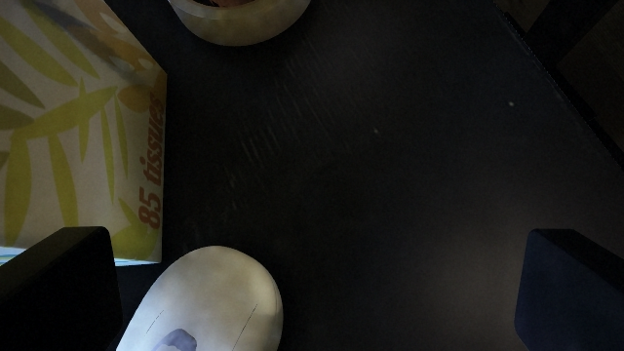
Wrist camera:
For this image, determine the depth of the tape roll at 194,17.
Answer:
0.207 m
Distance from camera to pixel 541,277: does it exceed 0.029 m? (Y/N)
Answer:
Y
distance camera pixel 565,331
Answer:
0.056 m
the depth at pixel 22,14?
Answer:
0.119 m
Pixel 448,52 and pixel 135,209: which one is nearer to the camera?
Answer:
Pixel 135,209
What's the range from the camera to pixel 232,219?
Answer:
0.199 m
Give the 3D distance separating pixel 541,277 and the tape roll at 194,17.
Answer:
0.207 m
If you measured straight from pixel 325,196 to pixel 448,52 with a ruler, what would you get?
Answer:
0.109 m
